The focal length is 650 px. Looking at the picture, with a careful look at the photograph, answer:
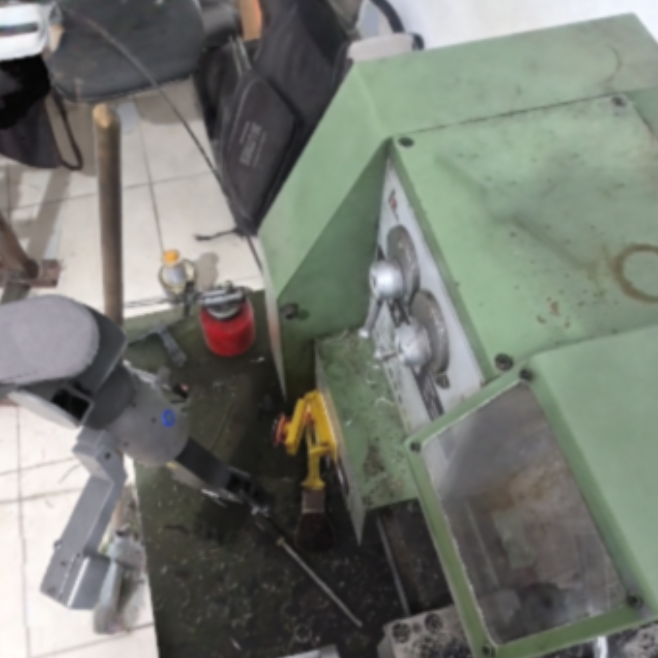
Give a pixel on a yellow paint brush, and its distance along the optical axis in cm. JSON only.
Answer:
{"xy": [316, 535], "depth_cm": 68.2}

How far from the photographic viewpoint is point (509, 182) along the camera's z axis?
430mm

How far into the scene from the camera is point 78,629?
1346 mm

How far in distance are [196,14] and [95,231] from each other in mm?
662

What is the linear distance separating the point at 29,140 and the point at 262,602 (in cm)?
150.6

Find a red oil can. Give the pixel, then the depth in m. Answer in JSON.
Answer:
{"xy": [229, 302], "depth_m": 0.751}

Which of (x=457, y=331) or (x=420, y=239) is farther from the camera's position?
(x=420, y=239)

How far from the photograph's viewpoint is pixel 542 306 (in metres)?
0.379

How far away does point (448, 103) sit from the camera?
0.467 m

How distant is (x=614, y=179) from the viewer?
1.420 feet

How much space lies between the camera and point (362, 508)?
0.563m

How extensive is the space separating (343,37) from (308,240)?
3.335ft

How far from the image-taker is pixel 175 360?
0.797 m

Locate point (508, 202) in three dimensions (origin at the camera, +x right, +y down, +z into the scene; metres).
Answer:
(0.113, -0.079, 0.421)

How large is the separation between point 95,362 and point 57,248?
1.597 meters

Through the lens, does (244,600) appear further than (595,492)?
Yes

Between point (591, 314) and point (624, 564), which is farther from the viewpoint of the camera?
point (591, 314)

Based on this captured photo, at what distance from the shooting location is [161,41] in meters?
1.691

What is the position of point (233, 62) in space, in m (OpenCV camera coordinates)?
(-0.268, -0.734, 1.857)

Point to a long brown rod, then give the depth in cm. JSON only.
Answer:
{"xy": [107, 117], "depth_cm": 45.2}
